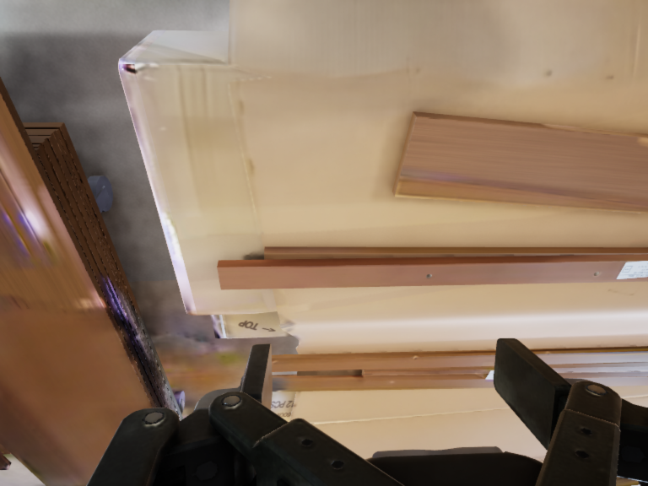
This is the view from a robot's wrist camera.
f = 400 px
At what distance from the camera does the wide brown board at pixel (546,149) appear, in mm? 532 mm
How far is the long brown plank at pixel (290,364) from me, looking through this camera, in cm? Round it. 107 cm
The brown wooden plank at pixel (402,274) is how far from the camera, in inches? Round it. 25 in
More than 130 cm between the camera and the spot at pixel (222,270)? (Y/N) N
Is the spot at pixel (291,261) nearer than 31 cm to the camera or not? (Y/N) N
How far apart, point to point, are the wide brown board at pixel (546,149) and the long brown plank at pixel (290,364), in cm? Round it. 80 cm
